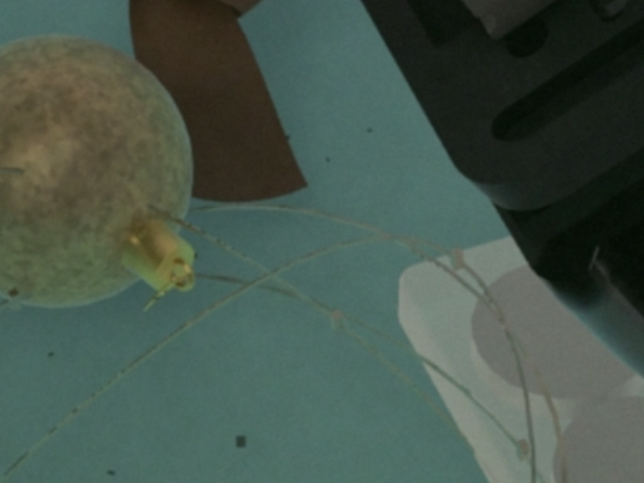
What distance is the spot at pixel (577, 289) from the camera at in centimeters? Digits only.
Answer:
24.0
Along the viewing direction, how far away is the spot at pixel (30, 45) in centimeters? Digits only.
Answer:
46.2
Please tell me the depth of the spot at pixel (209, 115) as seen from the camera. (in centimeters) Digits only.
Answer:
50.1
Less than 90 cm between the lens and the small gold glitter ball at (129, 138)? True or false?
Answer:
True
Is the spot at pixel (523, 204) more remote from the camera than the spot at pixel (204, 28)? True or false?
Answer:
False
